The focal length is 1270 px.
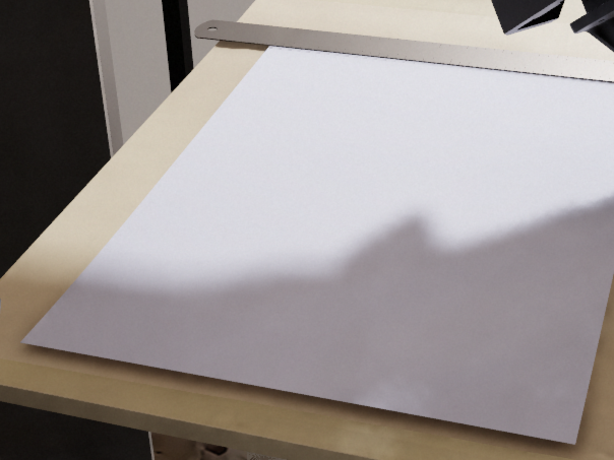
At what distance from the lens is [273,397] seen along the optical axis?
466 millimetres

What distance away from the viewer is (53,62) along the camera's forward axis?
0.997 m

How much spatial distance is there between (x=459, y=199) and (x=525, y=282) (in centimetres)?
7.0

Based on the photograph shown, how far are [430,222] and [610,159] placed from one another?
0.104 metres

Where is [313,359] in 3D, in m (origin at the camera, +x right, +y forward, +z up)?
(0.003, 0.480, -0.049)

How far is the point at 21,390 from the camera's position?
47.7cm

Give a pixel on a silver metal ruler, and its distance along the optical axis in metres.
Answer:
(542, 67), 0.685 metres

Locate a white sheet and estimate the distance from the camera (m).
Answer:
[292, 251], 0.545 m

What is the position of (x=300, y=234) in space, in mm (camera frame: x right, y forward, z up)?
(-3, 557, -2)

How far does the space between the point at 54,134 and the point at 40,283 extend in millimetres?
515

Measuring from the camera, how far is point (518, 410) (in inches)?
17.73

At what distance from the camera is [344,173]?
60.0 cm

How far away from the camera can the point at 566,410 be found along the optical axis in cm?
45.0

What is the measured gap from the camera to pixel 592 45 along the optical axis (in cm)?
71.4

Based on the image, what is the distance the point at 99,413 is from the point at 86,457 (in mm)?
771

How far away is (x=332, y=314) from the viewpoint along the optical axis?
50.5 centimetres
